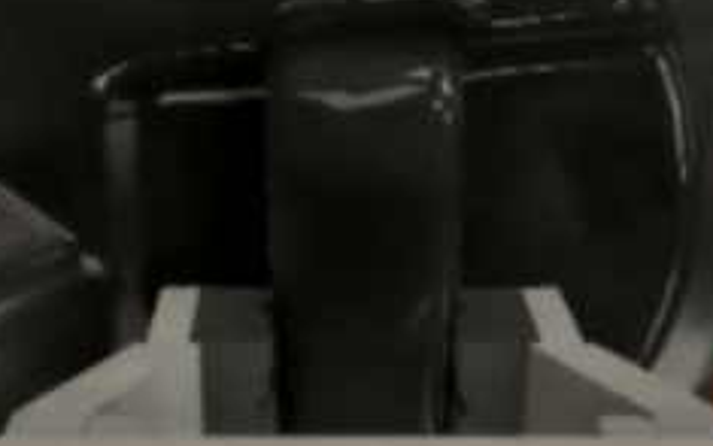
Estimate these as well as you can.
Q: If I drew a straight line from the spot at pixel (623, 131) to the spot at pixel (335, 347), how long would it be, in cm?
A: 5.4 centimeters or so.
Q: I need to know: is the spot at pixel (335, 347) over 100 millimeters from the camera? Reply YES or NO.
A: YES
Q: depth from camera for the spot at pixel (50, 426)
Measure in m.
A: I'd say 0.113 meters.
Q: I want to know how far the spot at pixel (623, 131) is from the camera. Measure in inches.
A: Depth: 6.2 inches.
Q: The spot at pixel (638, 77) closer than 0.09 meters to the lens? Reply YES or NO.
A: NO
